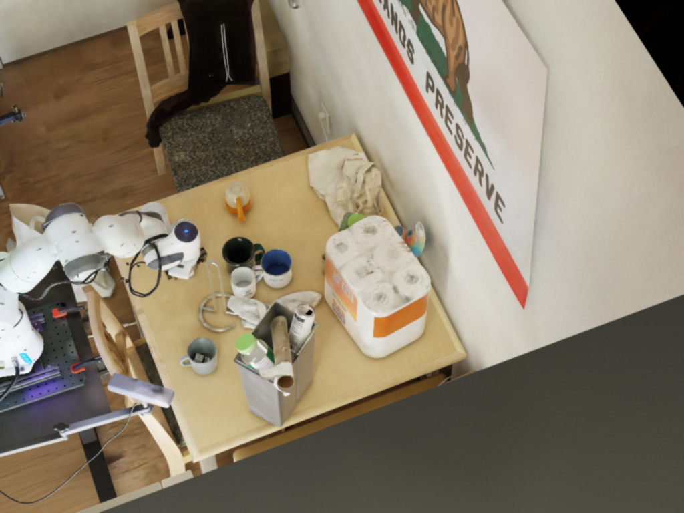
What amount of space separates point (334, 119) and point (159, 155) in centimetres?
77.8

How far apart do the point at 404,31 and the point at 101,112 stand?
7.413 feet

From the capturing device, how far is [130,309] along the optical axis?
547.4 cm

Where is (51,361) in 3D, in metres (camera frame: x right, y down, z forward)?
(-0.884, 0.321, 4.485)

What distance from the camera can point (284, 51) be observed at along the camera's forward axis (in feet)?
18.260

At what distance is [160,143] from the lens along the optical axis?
5445mm

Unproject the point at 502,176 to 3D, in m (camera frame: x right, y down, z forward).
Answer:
(0.393, -0.197, 3.597)

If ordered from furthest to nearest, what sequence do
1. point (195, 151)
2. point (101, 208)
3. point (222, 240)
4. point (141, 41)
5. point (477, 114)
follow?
point (141, 41), point (101, 208), point (195, 151), point (222, 240), point (477, 114)

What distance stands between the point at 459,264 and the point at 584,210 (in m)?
1.149

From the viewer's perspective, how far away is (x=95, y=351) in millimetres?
5387

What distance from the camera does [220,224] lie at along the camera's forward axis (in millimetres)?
4748

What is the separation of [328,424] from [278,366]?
20.29 inches

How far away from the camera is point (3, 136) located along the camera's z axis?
5.875m

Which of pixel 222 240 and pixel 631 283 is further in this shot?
pixel 222 240

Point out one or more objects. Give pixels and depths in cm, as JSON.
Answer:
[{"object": "cream cloth bag", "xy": [343, 167], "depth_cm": 475.2}, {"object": "dark green mug", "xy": [238, 249], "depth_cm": 465.9}, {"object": "grey mug", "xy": [200, 347], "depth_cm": 447.9}, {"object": "cardboard tube", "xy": [283, 367], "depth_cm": 401.2}]

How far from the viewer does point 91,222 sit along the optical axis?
18.594ft

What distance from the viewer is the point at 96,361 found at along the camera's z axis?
4.463m

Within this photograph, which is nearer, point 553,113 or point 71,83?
point 553,113
